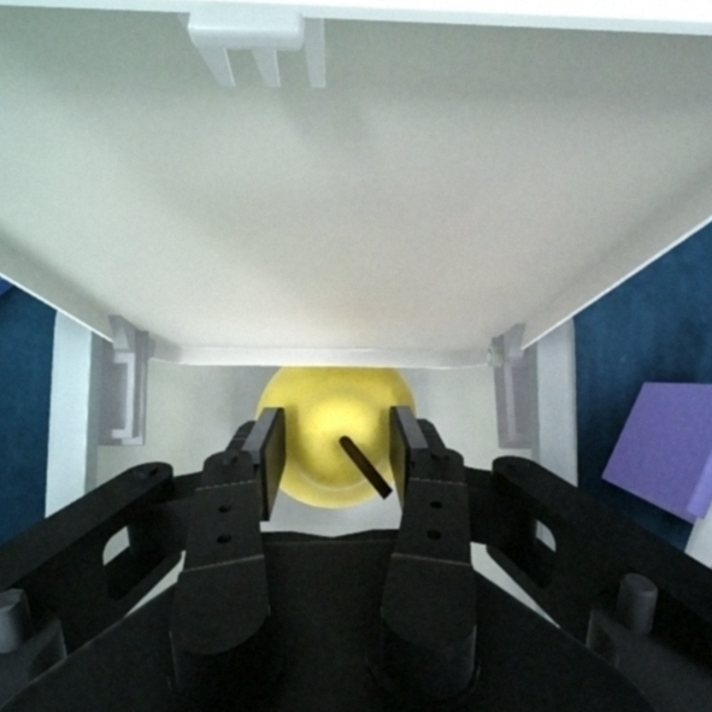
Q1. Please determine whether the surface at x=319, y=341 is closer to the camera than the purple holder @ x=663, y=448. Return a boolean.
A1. True

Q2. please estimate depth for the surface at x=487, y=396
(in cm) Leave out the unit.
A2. 18.2

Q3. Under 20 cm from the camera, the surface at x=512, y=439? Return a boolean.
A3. True

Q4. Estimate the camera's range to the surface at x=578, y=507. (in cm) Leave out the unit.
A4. 9.0

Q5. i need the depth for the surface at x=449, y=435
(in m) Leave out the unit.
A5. 0.233

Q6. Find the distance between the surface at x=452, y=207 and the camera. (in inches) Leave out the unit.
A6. 2.7

